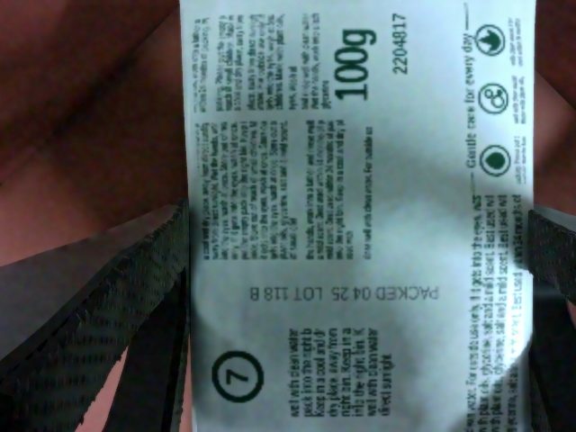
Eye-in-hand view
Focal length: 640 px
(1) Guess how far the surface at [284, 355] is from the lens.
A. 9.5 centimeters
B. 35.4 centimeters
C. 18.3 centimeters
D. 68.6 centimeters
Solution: A. 9.5 centimeters
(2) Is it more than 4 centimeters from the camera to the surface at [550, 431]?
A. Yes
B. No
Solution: A. Yes
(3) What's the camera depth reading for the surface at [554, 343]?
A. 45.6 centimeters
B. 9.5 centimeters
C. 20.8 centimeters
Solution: B. 9.5 centimeters
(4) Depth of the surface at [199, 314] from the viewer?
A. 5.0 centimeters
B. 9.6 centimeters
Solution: B. 9.6 centimeters
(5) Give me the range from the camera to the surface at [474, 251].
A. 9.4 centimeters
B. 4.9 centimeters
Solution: A. 9.4 centimeters
